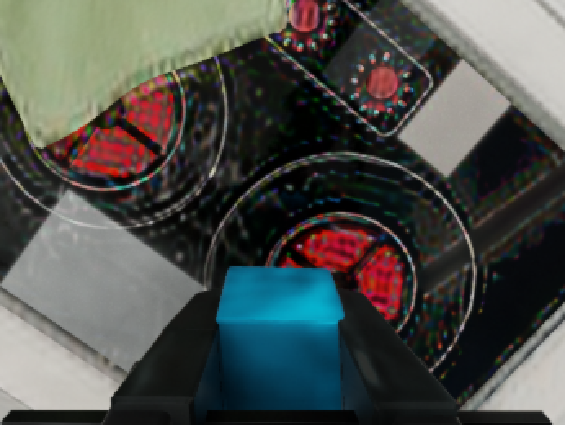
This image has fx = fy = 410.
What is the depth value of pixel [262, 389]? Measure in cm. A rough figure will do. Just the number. 10
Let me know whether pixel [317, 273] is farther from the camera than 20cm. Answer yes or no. No
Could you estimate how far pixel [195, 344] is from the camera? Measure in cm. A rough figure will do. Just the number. 9
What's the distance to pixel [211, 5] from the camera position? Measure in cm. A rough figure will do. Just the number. 14
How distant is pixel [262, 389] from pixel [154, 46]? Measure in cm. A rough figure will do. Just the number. 12
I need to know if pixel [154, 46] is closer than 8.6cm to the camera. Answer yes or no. No
